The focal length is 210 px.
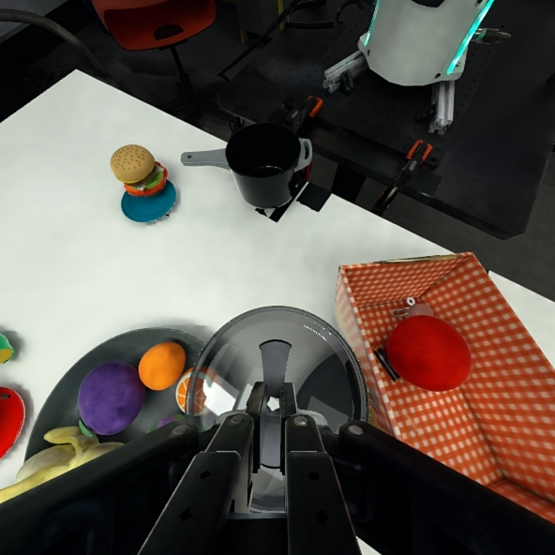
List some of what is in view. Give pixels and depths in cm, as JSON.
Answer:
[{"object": "dark curved tube", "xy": [42, 22], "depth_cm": 81.5}, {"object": "black saucepan", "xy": [260, 182], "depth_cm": 30.3}, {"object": "orange chair", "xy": [166, 21], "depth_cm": 108.5}, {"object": "toy hamburger", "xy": [132, 158], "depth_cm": 33.8}, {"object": "purple toy vegetable", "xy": [111, 400], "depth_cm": 24.2}, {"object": "red toy fruit", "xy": [418, 345], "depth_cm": 20.9}]

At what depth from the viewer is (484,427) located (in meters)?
0.24

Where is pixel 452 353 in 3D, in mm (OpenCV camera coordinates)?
(167, 73, 196)

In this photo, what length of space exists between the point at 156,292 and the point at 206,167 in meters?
0.26

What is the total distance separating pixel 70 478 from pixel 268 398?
7.9 centimetres

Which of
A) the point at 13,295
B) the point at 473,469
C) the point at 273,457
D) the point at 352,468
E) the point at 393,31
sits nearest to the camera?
the point at 352,468

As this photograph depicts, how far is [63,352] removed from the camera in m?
0.32

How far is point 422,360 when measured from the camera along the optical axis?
0.20 meters

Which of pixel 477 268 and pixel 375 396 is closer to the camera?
pixel 375 396

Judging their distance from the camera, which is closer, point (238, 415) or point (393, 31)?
point (238, 415)

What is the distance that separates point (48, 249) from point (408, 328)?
568mm

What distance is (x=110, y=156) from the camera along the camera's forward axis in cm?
43.7

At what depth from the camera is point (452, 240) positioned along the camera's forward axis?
116.9 cm

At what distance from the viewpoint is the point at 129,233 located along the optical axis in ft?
1.25

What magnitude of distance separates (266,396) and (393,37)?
506 mm

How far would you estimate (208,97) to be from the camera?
4.708ft

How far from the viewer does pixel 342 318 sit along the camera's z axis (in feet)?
0.81

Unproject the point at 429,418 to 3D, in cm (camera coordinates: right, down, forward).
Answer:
(17.9, 16.5, 24.3)
